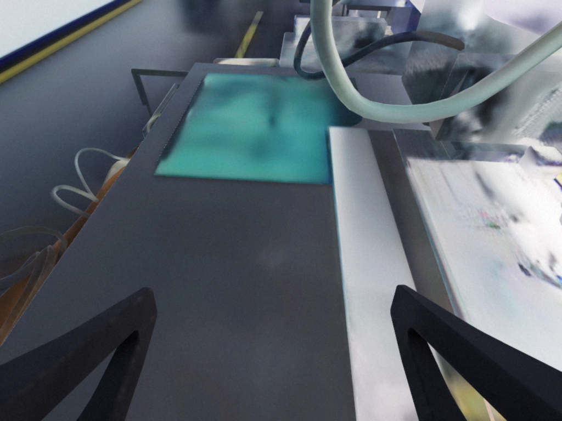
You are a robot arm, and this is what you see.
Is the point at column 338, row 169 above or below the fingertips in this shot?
Above

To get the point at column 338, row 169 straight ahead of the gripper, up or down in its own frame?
Down

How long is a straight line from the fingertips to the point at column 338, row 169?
379mm

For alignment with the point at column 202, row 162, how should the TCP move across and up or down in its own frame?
Left 123mm, down 75mm

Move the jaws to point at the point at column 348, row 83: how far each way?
Right 35mm, up 69mm

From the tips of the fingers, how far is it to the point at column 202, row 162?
408mm

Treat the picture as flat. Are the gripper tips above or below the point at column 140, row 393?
Above

